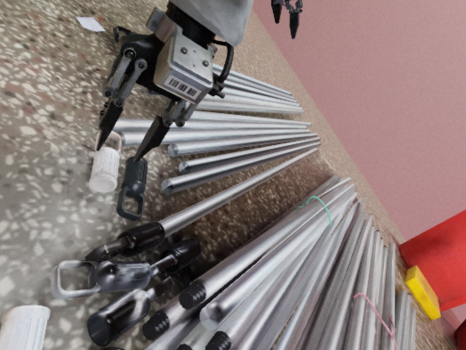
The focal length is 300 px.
Could you tell me the width of the black cap @ 114,272, in cm? Answer in JSON.
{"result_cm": 2.6}
Please tell me whether the black cap @ 114,272 or the white plastic cap @ 103,166 is farther from the camera. Answer in JSON.
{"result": "white plastic cap"}
